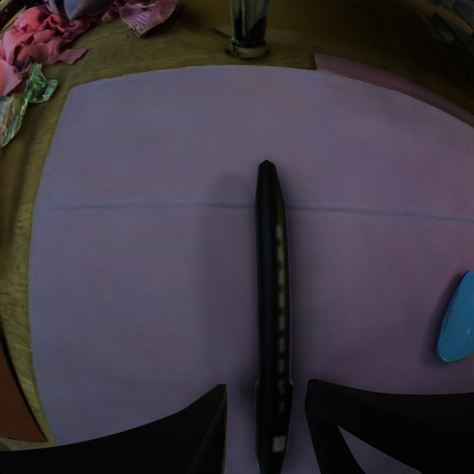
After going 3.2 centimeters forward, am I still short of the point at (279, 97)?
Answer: No
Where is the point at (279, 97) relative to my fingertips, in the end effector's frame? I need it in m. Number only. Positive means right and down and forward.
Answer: 0.01, -0.12, 0.02
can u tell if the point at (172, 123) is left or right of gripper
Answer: left
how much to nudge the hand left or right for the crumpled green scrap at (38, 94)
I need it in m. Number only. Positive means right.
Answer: -0.15
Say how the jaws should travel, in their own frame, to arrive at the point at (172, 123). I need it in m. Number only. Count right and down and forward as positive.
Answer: -0.04, -0.11, 0.01
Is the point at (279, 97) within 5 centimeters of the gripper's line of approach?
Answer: No
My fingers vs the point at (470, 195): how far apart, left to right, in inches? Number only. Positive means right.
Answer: 5
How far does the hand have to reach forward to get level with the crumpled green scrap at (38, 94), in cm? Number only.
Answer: 2
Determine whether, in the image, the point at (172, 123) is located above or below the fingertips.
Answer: Above
